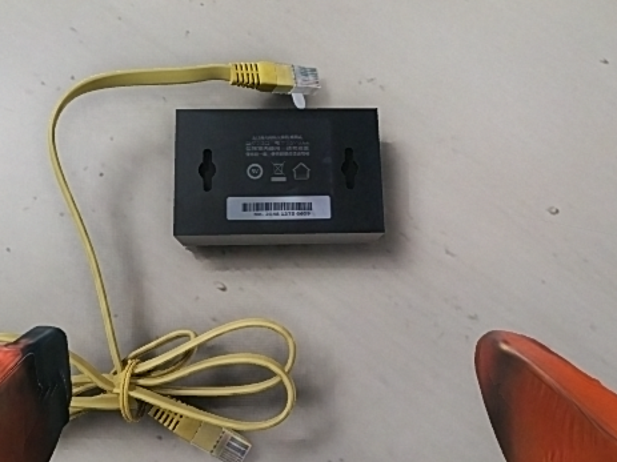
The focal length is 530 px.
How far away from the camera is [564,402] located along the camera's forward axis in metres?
0.10

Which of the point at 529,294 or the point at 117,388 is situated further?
the point at 529,294

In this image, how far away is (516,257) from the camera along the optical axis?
0.23m

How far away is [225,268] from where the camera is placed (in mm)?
223

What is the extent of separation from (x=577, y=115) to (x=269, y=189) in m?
0.15

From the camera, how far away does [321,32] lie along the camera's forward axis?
0.25 metres

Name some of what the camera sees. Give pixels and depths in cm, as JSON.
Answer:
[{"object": "black network box", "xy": [335, 189], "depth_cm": 20.9}, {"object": "yellow ethernet cable", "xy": [304, 80], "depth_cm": 23.1}]

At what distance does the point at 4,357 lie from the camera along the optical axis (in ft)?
0.32

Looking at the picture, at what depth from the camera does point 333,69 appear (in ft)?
0.80

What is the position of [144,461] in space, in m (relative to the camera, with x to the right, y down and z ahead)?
(-0.065, 0.091, 0.206)

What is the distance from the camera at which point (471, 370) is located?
8.73 inches

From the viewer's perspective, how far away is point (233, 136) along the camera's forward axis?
0.692 ft

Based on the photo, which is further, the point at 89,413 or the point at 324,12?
the point at 324,12

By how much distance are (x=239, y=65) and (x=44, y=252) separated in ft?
0.37

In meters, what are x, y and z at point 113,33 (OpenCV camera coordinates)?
(-0.090, -0.091, 0.241)

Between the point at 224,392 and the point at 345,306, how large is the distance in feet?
0.20

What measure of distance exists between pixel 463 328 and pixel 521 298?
0.095 feet

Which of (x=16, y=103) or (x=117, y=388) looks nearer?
(x=117, y=388)
